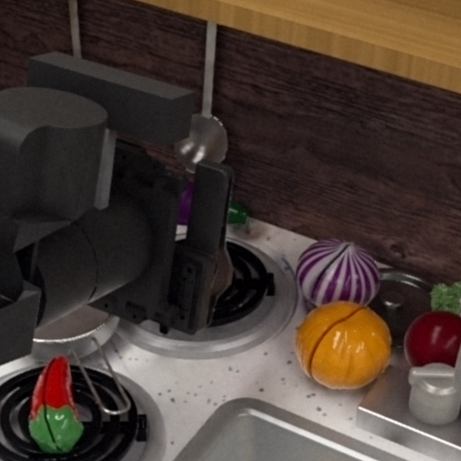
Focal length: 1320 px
- Camera-to-orange pumpkin at pixel (x=337, y=345) range? Tell me briefly.
- 85.7 cm or so.
- To pick up the red pepper at pixel (x=55, y=390), how wide is it across? Tell me briefly.
- Roughly 2.7 cm.
- distance from camera to the tap knob at pixel (x=441, y=401)? Answer in a sentence.
- It's about 82.5 cm away.
- How much jaw opening does the orange pumpkin at pixel (x=337, y=345) require? Tell me briefly.
- Roughly 6.3 cm.
